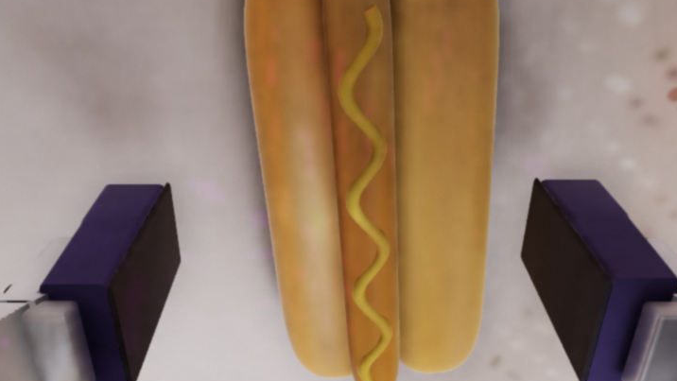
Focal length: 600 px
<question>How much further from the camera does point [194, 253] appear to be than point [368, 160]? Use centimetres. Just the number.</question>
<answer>4.3</answer>
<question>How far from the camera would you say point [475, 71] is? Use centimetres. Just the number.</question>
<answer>10.1</answer>
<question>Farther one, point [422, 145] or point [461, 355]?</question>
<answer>point [461, 355]</answer>
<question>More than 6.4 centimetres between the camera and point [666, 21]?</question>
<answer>Yes</answer>
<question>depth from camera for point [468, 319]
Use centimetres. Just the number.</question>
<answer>12.6</answer>
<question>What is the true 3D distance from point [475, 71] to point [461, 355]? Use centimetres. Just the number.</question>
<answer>6.5</answer>
